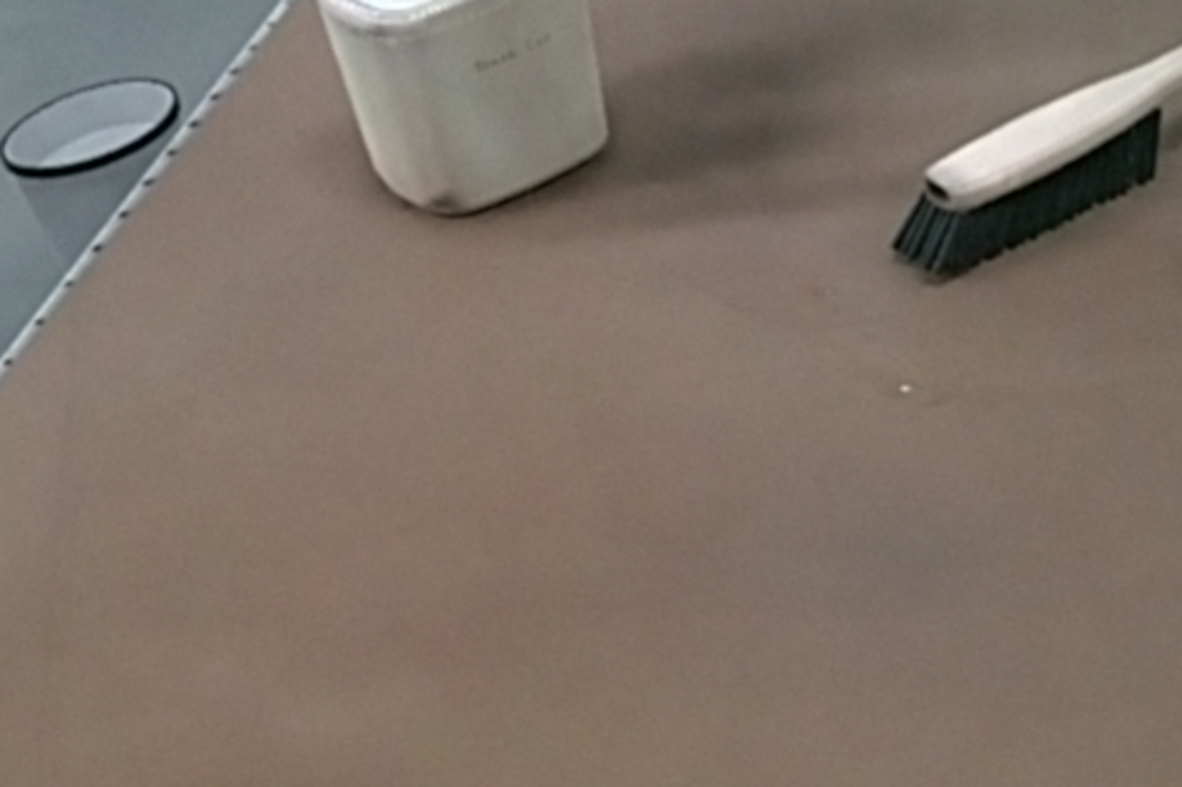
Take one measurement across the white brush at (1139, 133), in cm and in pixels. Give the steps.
Real size ≈ 4.8 cm
Endpoints: (1112, 77), (1156, 166)
Apparent size = sqrt((1156 - 1112)^2 + (166 - 77)^2) = 99 px
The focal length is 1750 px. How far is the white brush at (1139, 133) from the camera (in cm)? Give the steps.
Distance from the camera = focal length * real size / apparent size = 1750 * 4.8 / 99 = 84.8 cm
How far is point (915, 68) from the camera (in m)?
1.00
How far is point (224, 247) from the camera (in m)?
1.03
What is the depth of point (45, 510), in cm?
84.3
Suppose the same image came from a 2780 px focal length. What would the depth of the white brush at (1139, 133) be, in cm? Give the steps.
Distance from the camera = focal length * real size / apparent size = 2780 * 4.8 / 99 = 134.8 cm
